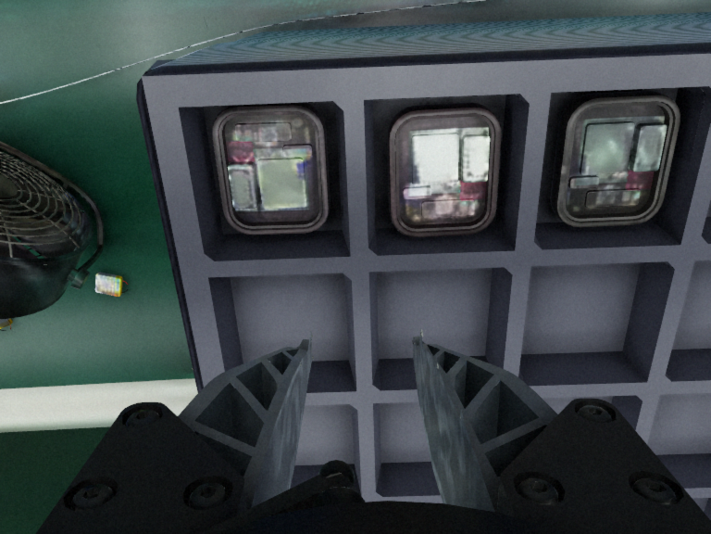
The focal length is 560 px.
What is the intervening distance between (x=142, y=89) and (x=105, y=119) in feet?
0.736

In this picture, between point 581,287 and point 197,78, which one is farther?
point 581,287

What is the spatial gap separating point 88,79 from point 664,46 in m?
0.323

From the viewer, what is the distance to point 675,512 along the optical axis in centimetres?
6.7

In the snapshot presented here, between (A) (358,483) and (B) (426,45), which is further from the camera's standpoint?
(A) (358,483)

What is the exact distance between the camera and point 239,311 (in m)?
0.215

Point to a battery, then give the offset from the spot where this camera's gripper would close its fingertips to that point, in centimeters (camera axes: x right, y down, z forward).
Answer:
[113, 284], offset (-18.0, -0.2, 26.3)

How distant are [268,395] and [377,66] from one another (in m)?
0.097

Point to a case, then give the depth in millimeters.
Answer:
(253, 146), 180 millimeters

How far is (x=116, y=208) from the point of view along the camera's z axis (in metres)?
0.392

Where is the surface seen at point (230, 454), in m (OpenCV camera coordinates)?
(-0.020, 0.031, 0.091)

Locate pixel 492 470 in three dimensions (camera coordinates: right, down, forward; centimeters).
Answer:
(2.1, 3.1, 8.5)

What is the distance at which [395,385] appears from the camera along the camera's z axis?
0.214 meters

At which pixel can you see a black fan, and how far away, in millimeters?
[43, 282], 316 millimeters

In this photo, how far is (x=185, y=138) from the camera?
0.558 ft

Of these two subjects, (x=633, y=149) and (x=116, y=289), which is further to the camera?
(x=116, y=289)

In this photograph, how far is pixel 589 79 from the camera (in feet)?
0.530

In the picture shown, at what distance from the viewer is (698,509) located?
6.8 cm

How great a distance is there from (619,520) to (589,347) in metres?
0.168

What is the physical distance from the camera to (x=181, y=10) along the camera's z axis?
1.102 ft
